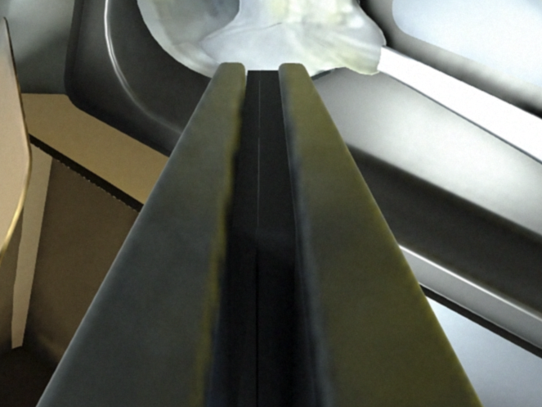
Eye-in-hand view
[INFO] the spot at pixel (195, 97) or the spot at pixel (220, 83) in front: the spot at pixel (220, 83)
[INFO] measured depth of the spot at pixel (145, 14): 30.2 centimetres
[INFO] the spot at pixel (508, 400) camera distance: 33.0 centimetres
[INFO] the spot at pixel (459, 377) observed depth: 2.7 centimetres
[INFO] depth of the spot at pixel (426, 23): 29.6 centimetres
[INFO] the spot at pixel (454, 179) depth: 30.9 centimetres
[INFO] the spot at pixel (220, 83) / the spot at pixel (195, 97) distance: 27.8 centimetres
[INFO] d(the spot at pixel (145, 14), the spot at pixel (459, 377)): 30.7 centimetres
